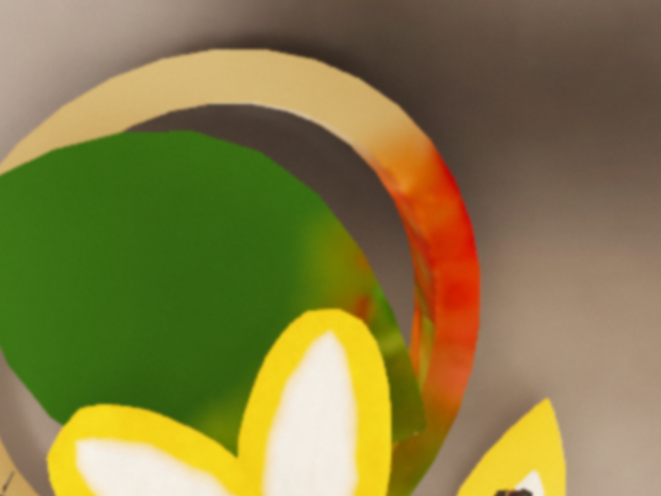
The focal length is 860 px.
What's the depth of the spot at pixel x=94, y=392 in this frame?
Options: 8.0 cm | 12.4 cm
Answer: 12.4 cm
Camera-to-tape roll at x=438, y=345 range?
Options: 7.0 cm | 3.7 cm | 13.3 cm
Answer: 13.3 cm
depth of the spot at pixel x=413, y=205
Options: 7.0 cm | 12.8 cm
Answer: 12.8 cm
Estimate the camera's range to the spot at pixel x=259, y=202.
Options: 12.1 cm | 5.5 cm
Answer: 12.1 cm
How far would I have to move to get from the spot at pixel x=275, y=330 to the tape roll at x=438, y=345 in a straight line?
Options: 2.6 cm | 3.9 cm
Answer: 2.6 cm
Please verify whether the lens is less than 7 cm from the spot at pixel x=173, y=382.
Options: Yes | No
Answer: No
Give me the depth of the spot at pixel x=166, y=428.
Options: 5.7 cm | 12.1 cm | 2.7 cm | 25.6 cm
Answer: 12.1 cm
